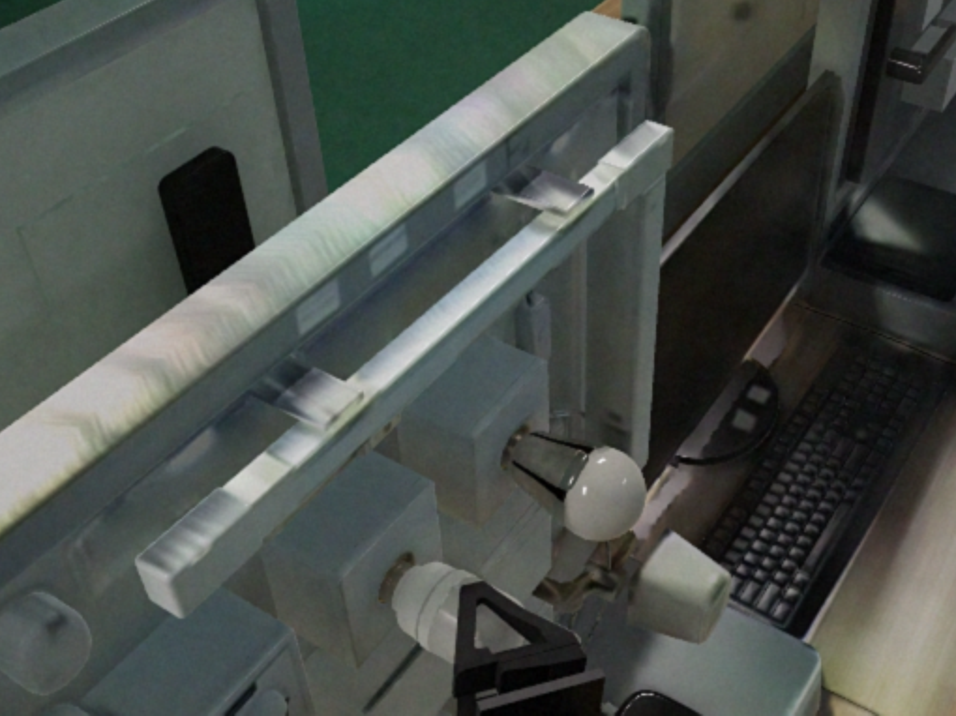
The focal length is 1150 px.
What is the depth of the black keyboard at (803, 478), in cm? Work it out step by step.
Physical size ~ 14.7 cm
Endpoints: (762, 455), (875, 518)
Size in the image = sqrt((875 - 762)**2 + (518 - 455)**2) = 129 px
Depth = focal length * physical size / size in the image = 1150 * 14.7 / 129 = 131.0 cm
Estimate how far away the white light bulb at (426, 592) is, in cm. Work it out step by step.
Physical size ~ 4.3 cm
Endpoints: (412, 637), (437, 562)
Size in the image = sqrt((437 - 412)**2 + (637 - 562)**2) = 79 px
Depth = focal length * physical size / size in the image = 1150 * 4.3 / 79 = 62.6 cm
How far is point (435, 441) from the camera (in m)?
0.715
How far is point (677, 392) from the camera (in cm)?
123.7
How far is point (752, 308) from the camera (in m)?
1.377
